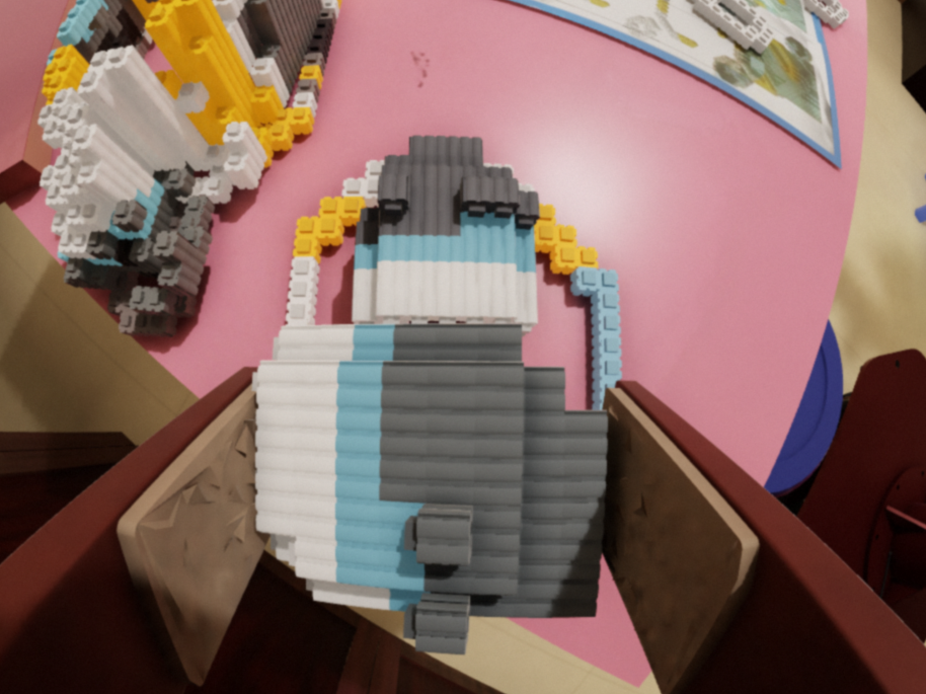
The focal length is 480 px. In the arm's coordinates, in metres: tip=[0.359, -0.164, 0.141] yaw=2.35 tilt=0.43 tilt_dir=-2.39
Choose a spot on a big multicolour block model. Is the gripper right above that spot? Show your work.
Big multicolour block model: pixel (105, 178)
Spot straight below the gripper: (432, 438)
Offset right in the picture ~ -0.077 m
Offset up in the picture ~ 0.054 m
Picture right, in the arm's axes = (cos(yaw), sin(yaw)) = (cos(2.35), sin(2.35)) = (-0.703, 0.711)
Picture up, in the arm's axes = (-sin(yaw), cos(yaw)) = (-0.711, -0.703)
Move = offset right * picture right + offset up * picture up = -0.077 * (-0.703, 0.711) + 0.054 * (-0.711, -0.703) = (0.016, -0.093) m
Target = tip + move = (0.359, -0.164) + (0.016, -0.093) = (0.375, -0.257) m
Distance to move = sqrt(0.016**2 + (-0.093)**2) = 0.094 m
Lined up (within 0.02 m)? 0.094 >= 0.02, so no
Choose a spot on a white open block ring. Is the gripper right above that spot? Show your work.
White open block ring: pixel (829, 14)
Spot straight below the gripper: (432, 438)
Offset right in the picture ~ 0.204 m
Offset up in the picture ~ 0.216 m
Picture right, in the arm's axes = (cos(yaw), sin(yaw)) = (cos(2.35), sin(2.35)) = (-0.703, 0.711)
Picture up, in the arm's axes = (-sin(yaw), cos(yaw)) = (-0.711, -0.703)
Move = offset right * picture right + offset up * picture up = 0.204 * (-0.703, 0.711) + 0.216 * (-0.711, -0.703) = (-0.297, -0.007) m
Target = tip + move = (0.359, -0.164) + (-0.297, -0.007) = (0.062, -0.171) m
Distance to move = sqrt((-0.297)**2 + (-0.007)**2) = 0.297 m
Lined up (within 0.02 m)? 0.297 >= 0.02, so no
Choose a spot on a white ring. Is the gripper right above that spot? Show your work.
White ring: pixel (757, 30)
Spot straight below the gripper: (432, 438)
Offset right in the picture ~ 0.130 m
Offset up in the picture ~ 0.164 m
Picture right, in the arm's axes = (cos(yaw), sin(yaw)) = (cos(2.35), sin(2.35)) = (-0.703, 0.711)
Picture up, in the arm's axes = (-sin(yaw), cos(yaw)) = (-0.711, -0.703)
Move = offset right * picture right + offset up * picture up = 0.130 * (-0.703, 0.711) + 0.164 * (-0.711, -0.703) = (-0.208, -0.023) m
Target = tip + move = (0.359, -0.164) + (-0.208, -0.023) = (0.151, -0.187) m
Distance to move = sqrt((-0.208)**2 + (-0.023)**2) = 0.209 m
Lined up (within 0.02 m)? 0.209 >= 0.02, so no
